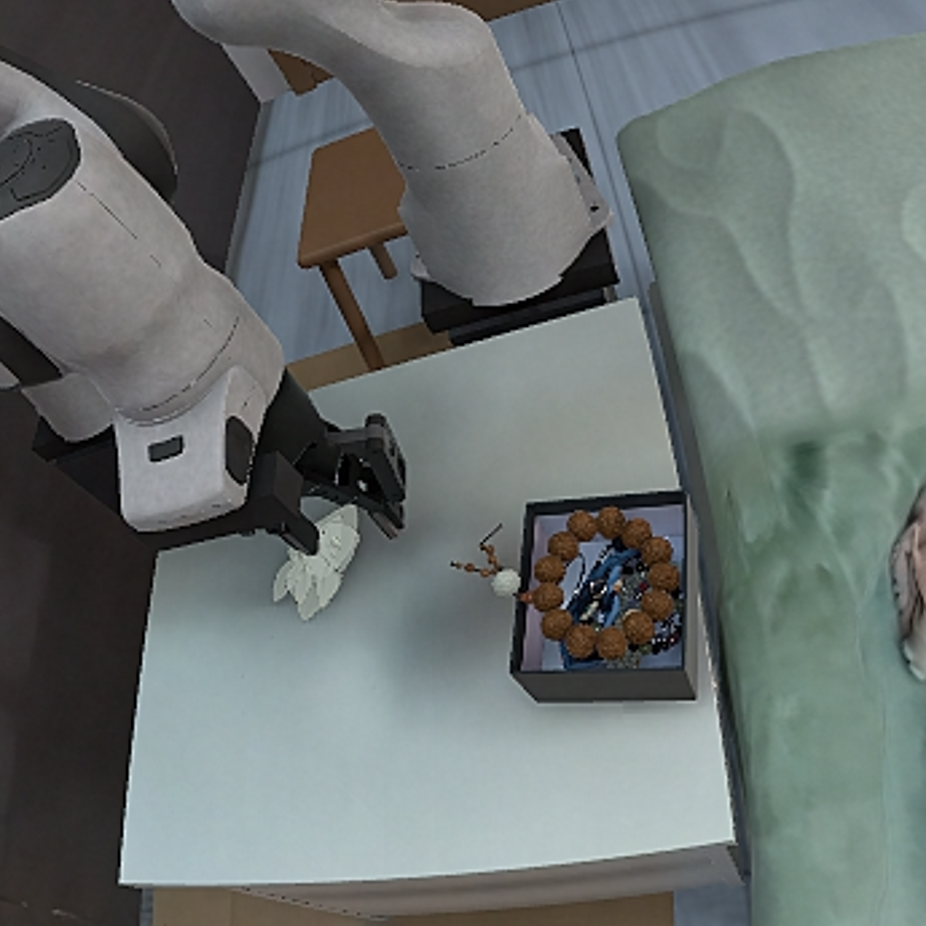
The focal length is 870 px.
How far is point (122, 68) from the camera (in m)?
1.455
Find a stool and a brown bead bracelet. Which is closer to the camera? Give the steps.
Stool: at (344, 213), depth: about 113.1 cm
Brown bead bracelet: at (610, 516), depth: about 52.2 cm
Comparison: 52.2 < 113.1
Closer to the camera: brown bead bracelet
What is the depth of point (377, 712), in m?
0.600
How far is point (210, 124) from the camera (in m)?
1.765
